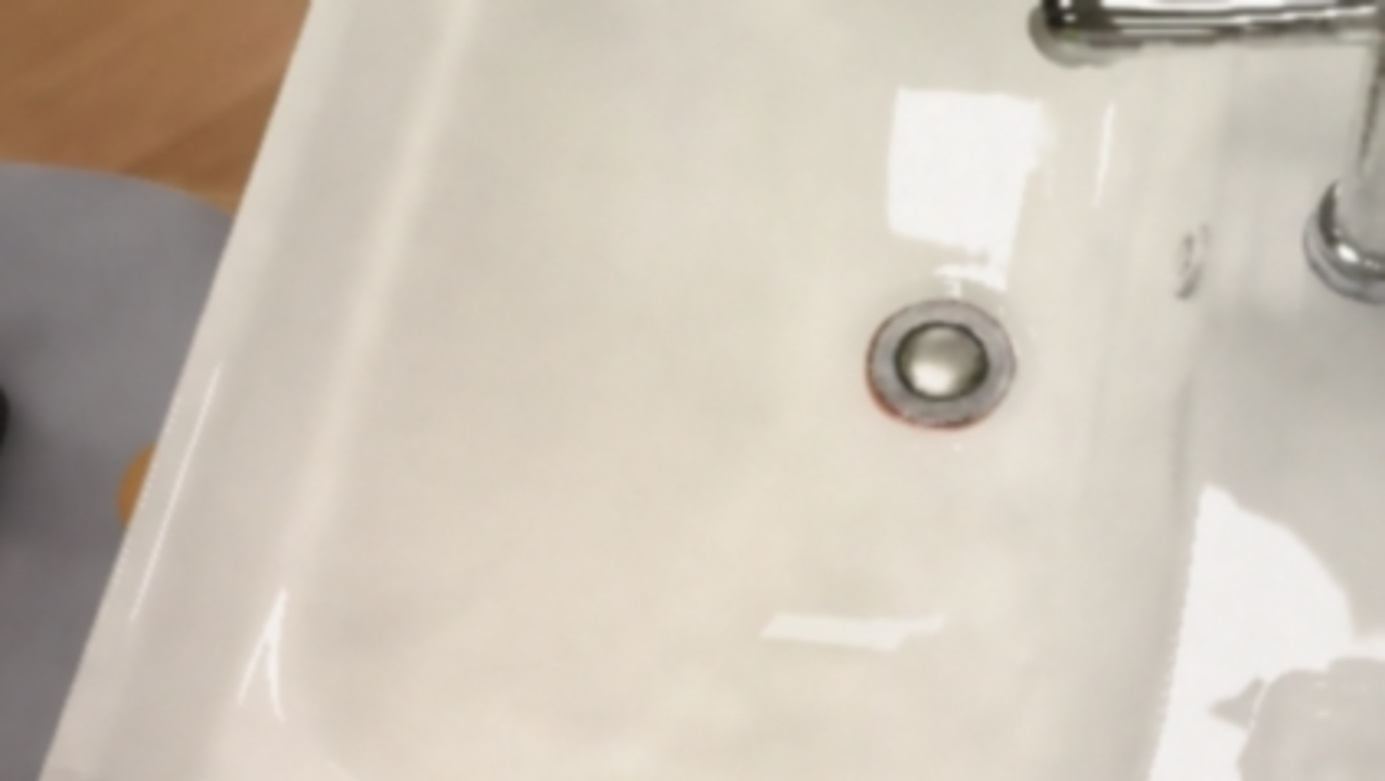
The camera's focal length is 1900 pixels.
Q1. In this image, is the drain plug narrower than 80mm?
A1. Yes

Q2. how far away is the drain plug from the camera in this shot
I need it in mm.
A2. 820mm

